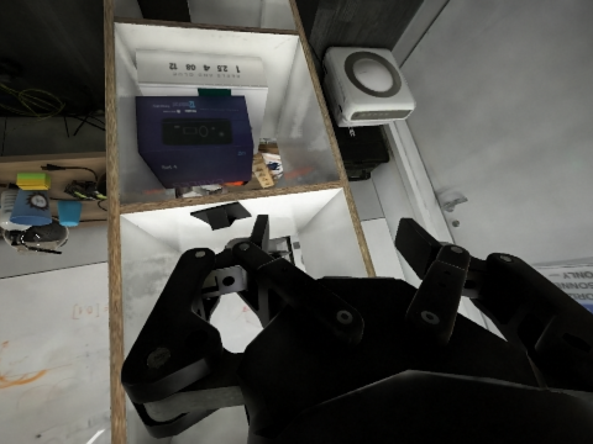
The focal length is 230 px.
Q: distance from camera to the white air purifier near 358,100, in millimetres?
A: Somewhere near 1171 mm.
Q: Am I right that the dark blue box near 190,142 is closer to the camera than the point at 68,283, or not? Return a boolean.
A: true
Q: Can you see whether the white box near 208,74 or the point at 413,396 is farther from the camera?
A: The white box near 208,74 lies farther out.
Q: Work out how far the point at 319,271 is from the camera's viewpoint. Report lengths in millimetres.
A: The point at 319,271 sits about 497 mm away.
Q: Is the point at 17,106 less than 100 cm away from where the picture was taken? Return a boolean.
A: false
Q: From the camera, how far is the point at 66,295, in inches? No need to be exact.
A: It's about 44 in away.
